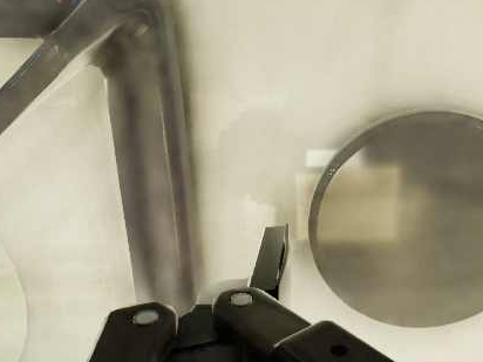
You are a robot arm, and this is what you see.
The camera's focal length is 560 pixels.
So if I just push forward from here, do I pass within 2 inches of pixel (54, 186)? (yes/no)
no
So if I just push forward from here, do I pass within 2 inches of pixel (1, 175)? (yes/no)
no
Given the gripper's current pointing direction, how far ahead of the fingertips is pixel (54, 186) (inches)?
The along-axis distance from the fingertips to pixel (54, 186) works out to 0.7 inches.
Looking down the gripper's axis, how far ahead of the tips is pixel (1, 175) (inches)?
The approach depth from the fingertips to pixel (1, 175) is about 0.7 inches.
